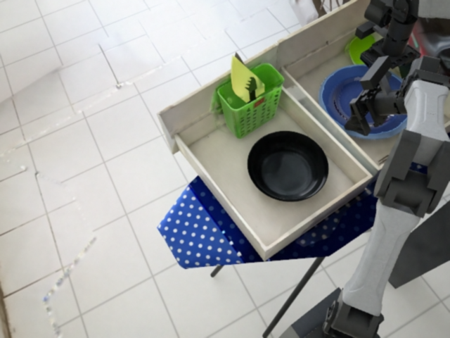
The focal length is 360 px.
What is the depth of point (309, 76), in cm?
110.5
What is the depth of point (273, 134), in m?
0.953
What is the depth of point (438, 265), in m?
1.273
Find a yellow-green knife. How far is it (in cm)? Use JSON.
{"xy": [243, 73], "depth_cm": 91.0}
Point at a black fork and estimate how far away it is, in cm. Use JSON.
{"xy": [252, 91], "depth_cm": 94.6}
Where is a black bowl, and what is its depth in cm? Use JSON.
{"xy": [299, 174], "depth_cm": 94.3}
